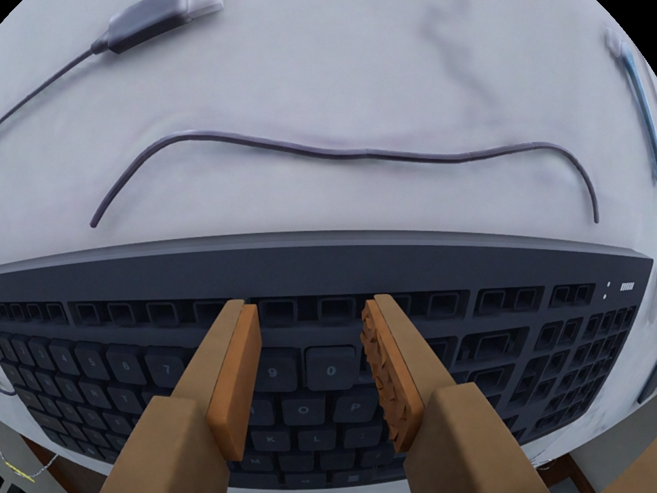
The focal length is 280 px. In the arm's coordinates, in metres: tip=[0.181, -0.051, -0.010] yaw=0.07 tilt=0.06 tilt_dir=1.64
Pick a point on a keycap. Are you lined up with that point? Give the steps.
Keycap: at (88, 351)
Where the gripper would land: (308, 291)
Offset right in the image ≈ -0.088 m
Offset up in the image ≈ -0.019 m
Image right, in the arm's axes = (cos(yaw), sin(yaw)) = (cos(0.07), sin(0.07)) = (0.998, 0.070)
Image up, in the arm's axes = (-sin(yaw), cos(yaw)) = (-0.070, 0.998)
Move = offset right × image right + offset up × image up = -0.088 × (0.998, 0.070) + (-0.019) × (-0.070, 0.998) = (-0.086, -0.025) m
Goal = tip + move = (0.181, -0.051) + (-0.086, -0.025) = (0.095, -0.076) m
Distance to move = √((-0.086)² + (-0.025)²) = 0.090 m
Lined up (within 0.02 m)? 0.090 ≥ 0.02, so no
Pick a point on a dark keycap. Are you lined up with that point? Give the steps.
Dark keycap: at (321, 375)
Where the gripper would land: (308, 291)
Offset right in the image ≈ 0.003 m
Offset up in the image ≈ -0.027 m
Image right, in the arm's axes = (cos(yaw), sin(yaw)) = (cos(0.07), sin(0.07)) = (0.998, 0.070)
Image up, in the arm's axes = (-sin(yaw), cos(yaw)) = (-0.070, 0.998)
Move = offset right × image right + offset up × image up = 0.003 × (0.998, 0.070) + (-0.027) × (-0.070, 0.998) = (0.005, -0.027) m
Goal = tip + move = (0.181, -0.051) + (0.005, -0.027) = (0.186, -0.078) m
Distance to move = √(0.005² + (-0.027)²) = 0.027 m
Lined up (within 0.02 m)? 0.027 ≥ 0.02, so no
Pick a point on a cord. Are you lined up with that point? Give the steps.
Cord: at (103, 206)
Where the gripper would land: (308, 291)
Offset right in the image ≈ -0.073 m
Offset up in the image ≈ 0.033 m
Image right, in the arm's axes = (cos(yaw), sin(yaw)) = (cos(0.07), sin(0.07)) = (0.998, 0.070)
Image up, in the arm's axes = (-sin(yaw), cos(yaw)) = (-0.070, 0.998)
Move = offset right × image right + offset up × image up = -0.073 × (0.998, 0.070) + 0.033 × (-0.070, 0.998) = (-0.075, 0.028) m
Goal = tip + move = (0.181, -0.051) + (-0.075, 0.028) = (0.106, -0.023) m
Distance to move = √((-0.075)² + 0.028²) = 0.080 m
Lined up (within 0.02 m)? 0.080 ≥ 0.02, so no
